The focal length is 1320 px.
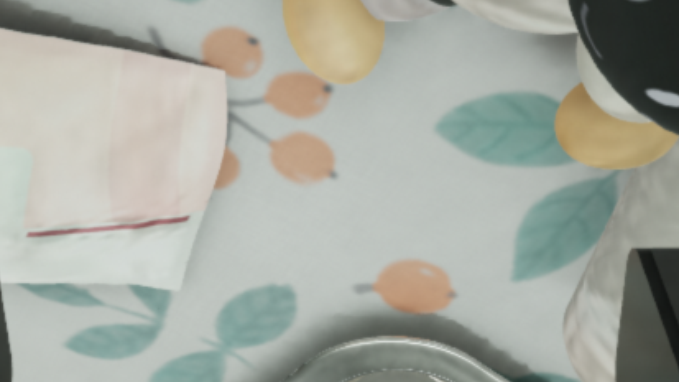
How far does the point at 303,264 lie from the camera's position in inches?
16.71

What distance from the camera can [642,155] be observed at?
0.323 m

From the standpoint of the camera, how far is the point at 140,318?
44.4cm

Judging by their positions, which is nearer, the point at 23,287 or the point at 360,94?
the point at 360,94

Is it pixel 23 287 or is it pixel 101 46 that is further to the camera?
pixel 23 287

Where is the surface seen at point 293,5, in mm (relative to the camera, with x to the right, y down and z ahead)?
(-11, -45, 323)

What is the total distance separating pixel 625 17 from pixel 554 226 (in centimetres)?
18.5

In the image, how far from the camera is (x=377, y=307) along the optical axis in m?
0.436

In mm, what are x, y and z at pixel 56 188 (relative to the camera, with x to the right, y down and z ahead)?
(-80, -1, 375)

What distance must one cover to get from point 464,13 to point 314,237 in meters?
0.094

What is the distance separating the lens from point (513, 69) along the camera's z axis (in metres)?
0.372

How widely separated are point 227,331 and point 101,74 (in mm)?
117

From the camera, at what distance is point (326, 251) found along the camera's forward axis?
0.420 meters

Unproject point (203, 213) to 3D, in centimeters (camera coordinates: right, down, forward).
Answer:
(-4.2, 0.7, 40.8)

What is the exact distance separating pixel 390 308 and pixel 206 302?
6.1 cm

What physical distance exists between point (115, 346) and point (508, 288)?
5.33 inches

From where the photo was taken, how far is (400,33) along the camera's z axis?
1.199 ft

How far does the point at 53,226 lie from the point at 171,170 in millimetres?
38

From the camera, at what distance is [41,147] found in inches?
14.43

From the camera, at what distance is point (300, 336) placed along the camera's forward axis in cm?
44.6

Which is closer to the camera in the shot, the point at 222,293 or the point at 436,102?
the point at 436,102
